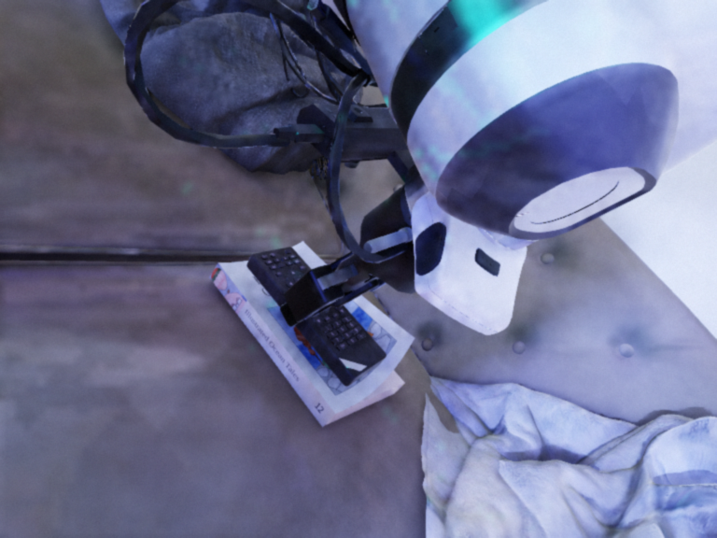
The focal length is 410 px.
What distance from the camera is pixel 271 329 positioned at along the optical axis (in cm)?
40.1

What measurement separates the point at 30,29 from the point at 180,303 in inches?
13.85

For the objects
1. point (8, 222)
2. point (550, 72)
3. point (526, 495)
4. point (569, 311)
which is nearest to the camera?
point (550, 72)

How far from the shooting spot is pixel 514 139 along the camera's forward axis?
5.06 inches

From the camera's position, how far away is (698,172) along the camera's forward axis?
64.2 cm

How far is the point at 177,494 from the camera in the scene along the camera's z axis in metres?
0.272

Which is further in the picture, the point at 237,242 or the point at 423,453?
the point at 237,242

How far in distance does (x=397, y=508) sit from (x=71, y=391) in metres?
0.275

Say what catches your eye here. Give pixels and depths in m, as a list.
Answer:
- black remote (322, 332): 0.380 m

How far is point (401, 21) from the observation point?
15.0 cm

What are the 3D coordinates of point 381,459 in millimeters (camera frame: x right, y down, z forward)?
(22, 181, 395)

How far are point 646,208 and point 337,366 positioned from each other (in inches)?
24.19

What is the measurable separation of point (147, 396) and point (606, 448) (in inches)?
20.26

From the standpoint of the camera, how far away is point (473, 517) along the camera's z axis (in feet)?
1.269

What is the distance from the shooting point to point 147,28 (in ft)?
0.629

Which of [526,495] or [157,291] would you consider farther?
[526,495]

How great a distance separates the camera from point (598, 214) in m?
0.193

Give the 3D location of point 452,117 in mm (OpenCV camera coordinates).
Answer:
(31, -51, 139)
